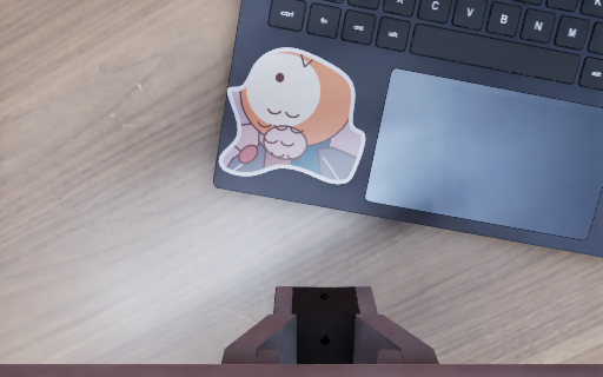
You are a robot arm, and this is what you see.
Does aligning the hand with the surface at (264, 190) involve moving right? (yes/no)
no
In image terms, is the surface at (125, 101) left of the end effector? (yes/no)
yes
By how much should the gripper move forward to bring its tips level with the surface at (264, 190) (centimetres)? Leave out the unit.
13.2
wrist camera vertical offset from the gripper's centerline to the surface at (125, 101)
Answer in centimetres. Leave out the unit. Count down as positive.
-3.6
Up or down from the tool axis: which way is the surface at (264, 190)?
down
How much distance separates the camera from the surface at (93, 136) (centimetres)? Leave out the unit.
29.3
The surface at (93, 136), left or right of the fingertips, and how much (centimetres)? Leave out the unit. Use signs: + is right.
-12.4
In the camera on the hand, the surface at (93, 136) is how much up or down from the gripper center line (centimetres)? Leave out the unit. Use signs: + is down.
-1.7
